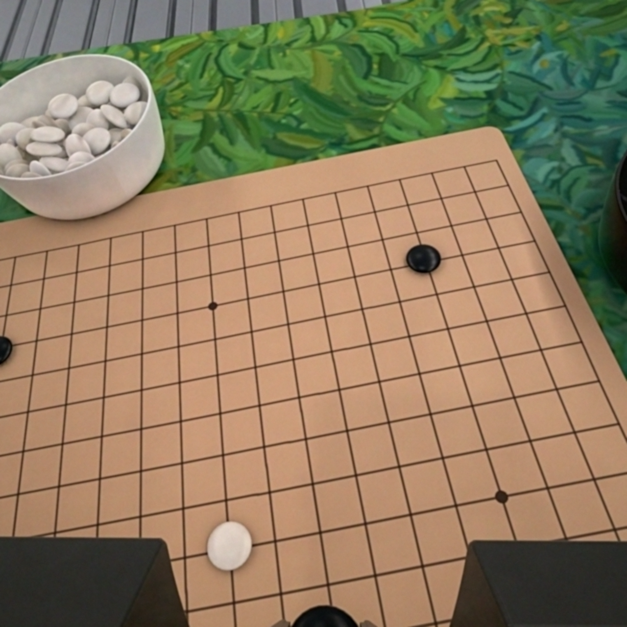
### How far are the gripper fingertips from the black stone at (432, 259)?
around 23 cm

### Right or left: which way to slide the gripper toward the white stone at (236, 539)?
left

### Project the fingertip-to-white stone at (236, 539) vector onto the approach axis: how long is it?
around 10 cm

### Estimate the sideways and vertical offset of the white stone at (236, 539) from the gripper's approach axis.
left 4 cm and down 6 cm

